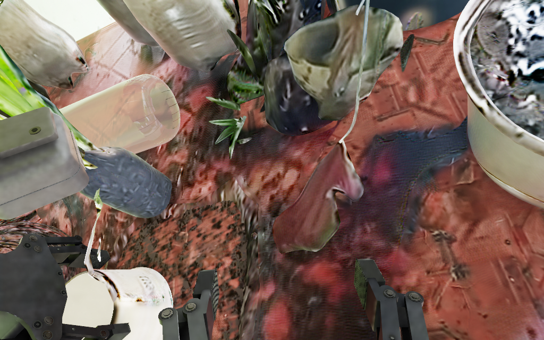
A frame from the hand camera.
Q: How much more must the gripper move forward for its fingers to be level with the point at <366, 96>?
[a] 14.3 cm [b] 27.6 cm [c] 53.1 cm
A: a
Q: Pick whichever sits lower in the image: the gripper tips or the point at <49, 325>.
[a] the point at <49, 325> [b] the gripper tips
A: a
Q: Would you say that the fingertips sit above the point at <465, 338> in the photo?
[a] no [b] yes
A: b
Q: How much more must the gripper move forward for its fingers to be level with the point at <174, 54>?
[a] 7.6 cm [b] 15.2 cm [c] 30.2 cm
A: c
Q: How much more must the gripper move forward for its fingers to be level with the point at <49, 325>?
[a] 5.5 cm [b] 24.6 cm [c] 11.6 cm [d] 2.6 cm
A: d
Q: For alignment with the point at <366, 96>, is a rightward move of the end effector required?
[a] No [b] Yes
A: b
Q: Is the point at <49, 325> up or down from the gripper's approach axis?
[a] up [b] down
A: b
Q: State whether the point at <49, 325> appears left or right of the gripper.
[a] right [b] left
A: b
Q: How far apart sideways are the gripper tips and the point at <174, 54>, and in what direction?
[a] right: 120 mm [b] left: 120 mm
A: b
